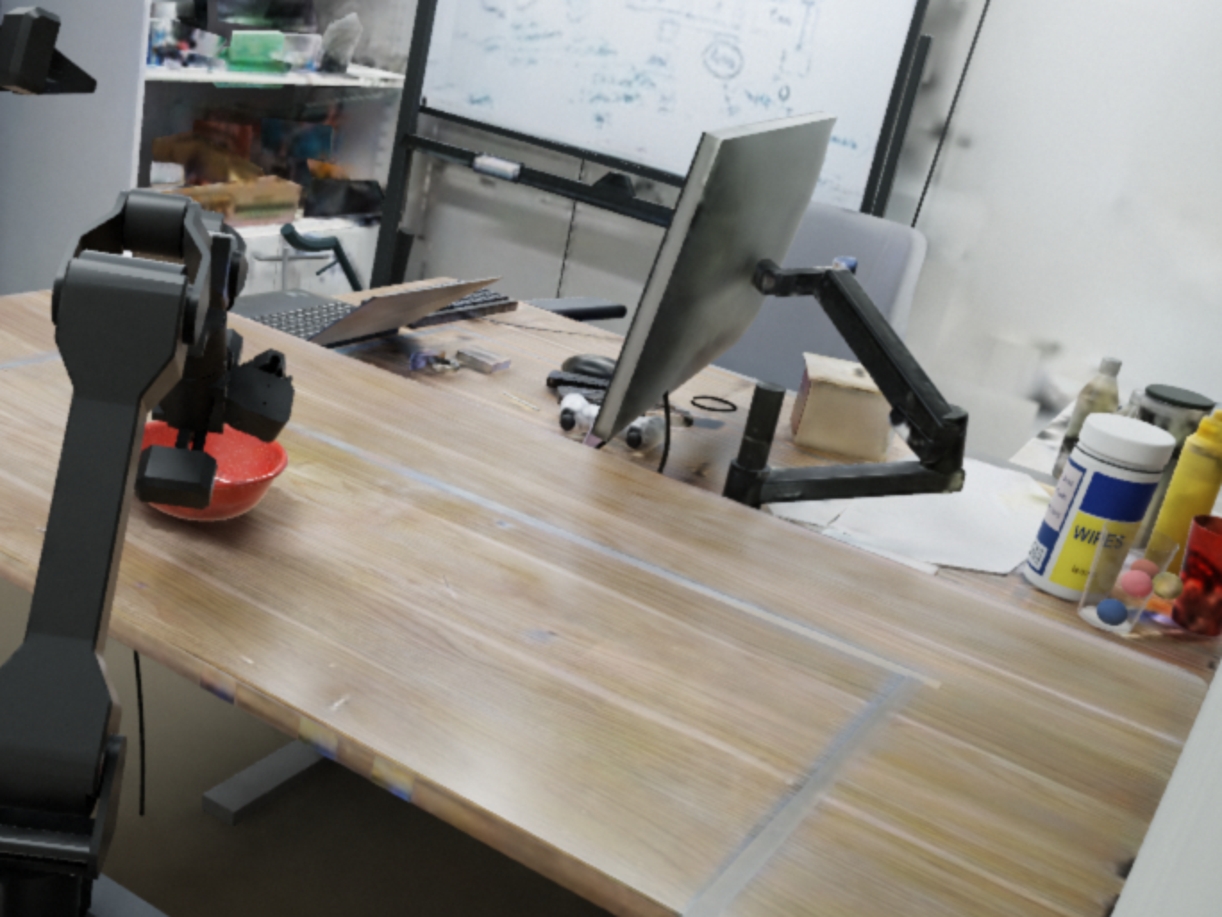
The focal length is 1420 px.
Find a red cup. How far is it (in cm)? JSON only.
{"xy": [1201, 601], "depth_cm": 166.1}
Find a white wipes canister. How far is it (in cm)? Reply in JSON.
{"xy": [1101, 456], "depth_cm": 166.8}
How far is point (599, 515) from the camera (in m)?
1.520
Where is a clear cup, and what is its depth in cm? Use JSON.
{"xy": [1138, 560], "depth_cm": 159.1}
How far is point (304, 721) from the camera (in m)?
1.060
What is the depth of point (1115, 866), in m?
1.052
